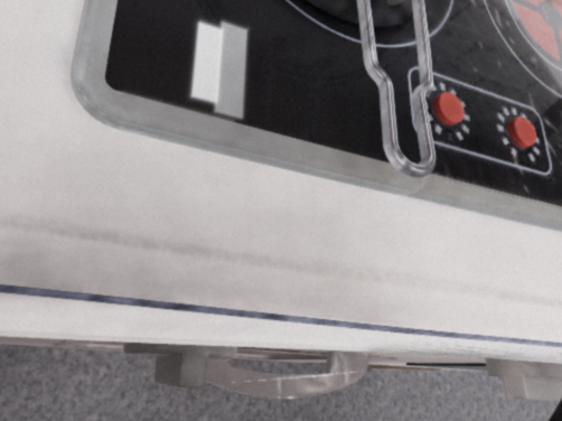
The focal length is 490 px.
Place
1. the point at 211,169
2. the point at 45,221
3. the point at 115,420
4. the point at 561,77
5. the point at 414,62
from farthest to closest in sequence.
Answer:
1. the point at 115,420
2. the point at 561,77
3. the point at 414,62
4. the point at 211,169
5. the point at 45,221

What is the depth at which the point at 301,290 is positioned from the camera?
0.134 metres

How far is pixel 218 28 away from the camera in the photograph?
0.454ft

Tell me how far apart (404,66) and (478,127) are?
0.118ft

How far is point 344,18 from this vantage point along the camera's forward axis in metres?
0.160

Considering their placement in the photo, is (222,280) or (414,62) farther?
(414,62)

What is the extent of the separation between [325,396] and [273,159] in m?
0.784

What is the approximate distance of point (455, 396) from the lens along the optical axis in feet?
3.223

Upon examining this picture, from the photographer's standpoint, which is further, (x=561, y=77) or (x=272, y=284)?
(x=561, y=77)

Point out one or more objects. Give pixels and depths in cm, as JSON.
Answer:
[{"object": "silver metal pot", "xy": [390, 0], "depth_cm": 14.9}]

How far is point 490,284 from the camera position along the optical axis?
0.169 metres

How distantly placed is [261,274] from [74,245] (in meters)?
0.047

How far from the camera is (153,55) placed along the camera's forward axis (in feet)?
0.412

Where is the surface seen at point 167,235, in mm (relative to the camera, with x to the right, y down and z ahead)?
(-28, 6, 119)

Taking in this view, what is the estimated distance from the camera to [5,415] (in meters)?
0.619

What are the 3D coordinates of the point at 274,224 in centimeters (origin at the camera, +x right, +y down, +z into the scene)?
(-0.2, 0.4, 13.5)

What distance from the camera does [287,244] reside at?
135 millimetres

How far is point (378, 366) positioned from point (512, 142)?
762 millimetres
